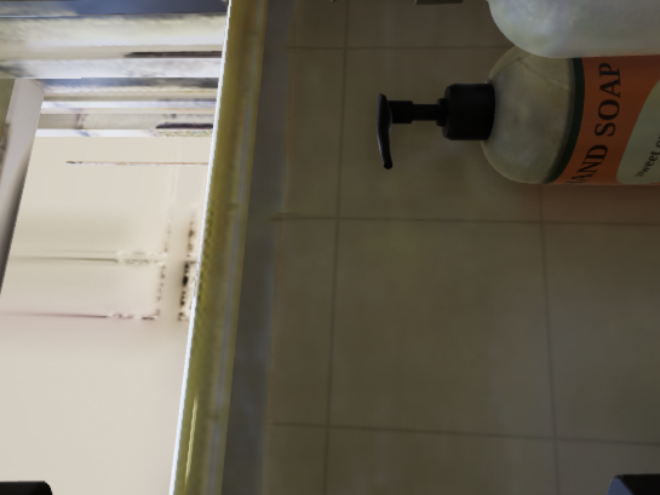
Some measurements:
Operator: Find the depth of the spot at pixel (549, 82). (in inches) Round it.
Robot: roughly 8 inches
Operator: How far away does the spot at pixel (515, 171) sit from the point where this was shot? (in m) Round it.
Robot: roughly 0.22 metres
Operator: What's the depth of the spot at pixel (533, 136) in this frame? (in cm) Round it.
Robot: roughly 21 centimetres
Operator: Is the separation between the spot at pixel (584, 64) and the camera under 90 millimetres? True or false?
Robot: false
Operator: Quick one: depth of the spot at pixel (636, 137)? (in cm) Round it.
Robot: roughly 20 centimetres
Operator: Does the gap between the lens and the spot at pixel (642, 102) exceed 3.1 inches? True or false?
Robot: true
